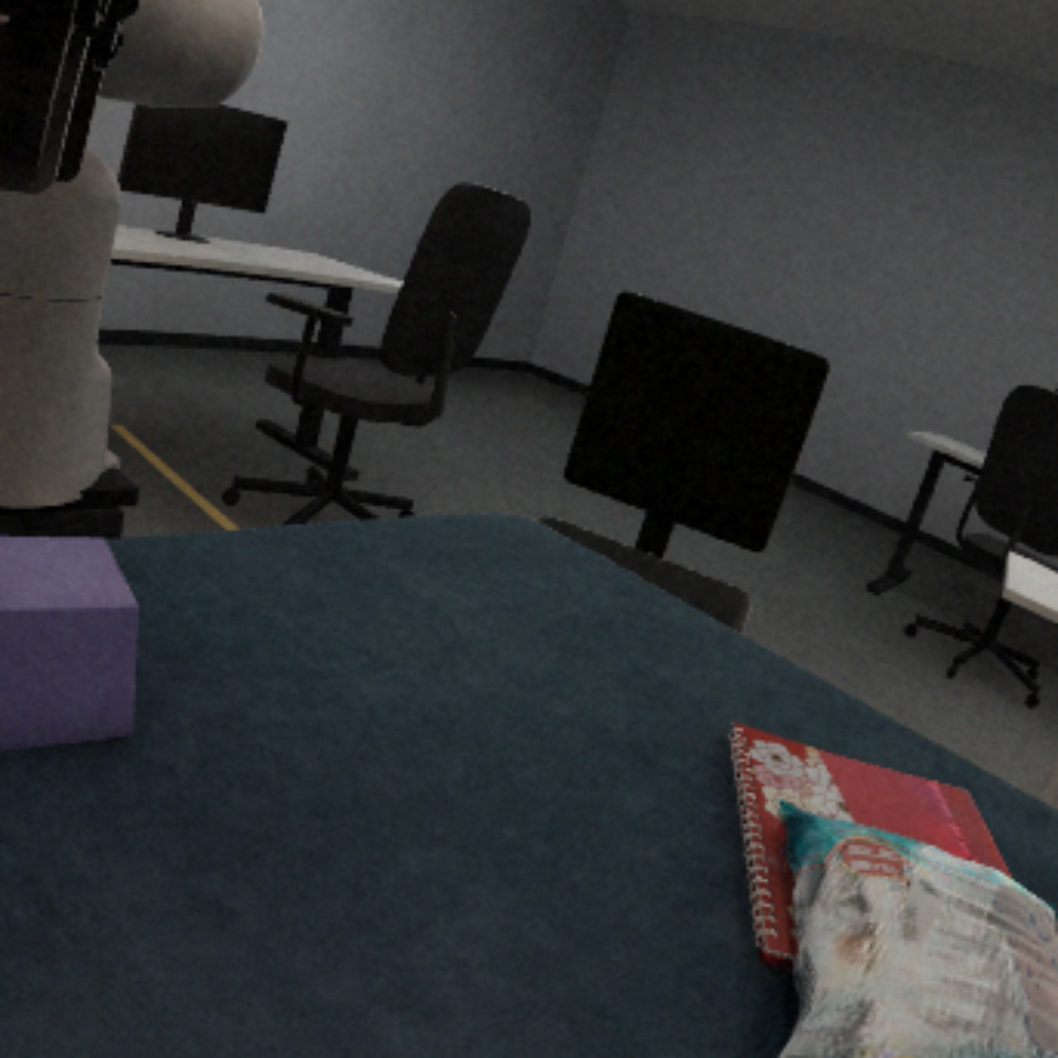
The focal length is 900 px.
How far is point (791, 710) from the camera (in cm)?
60.6
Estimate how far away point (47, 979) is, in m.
0.245
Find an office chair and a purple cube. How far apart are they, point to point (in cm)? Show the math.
Office chair: at (673, 414), depth ≈ 167.7 cm
Purple cube: at (60, 633), depth ≈ 33.8 cm
Offset in the image plane ≈ 57.5 cm
Depth offset = 167.7 - 33.8 = 133.9 cm
Straight-line distance = √(offset in the image plane² + depth offset²) = √(57.5² + 133.9²) = 145.7 cm
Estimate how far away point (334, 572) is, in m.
0.618
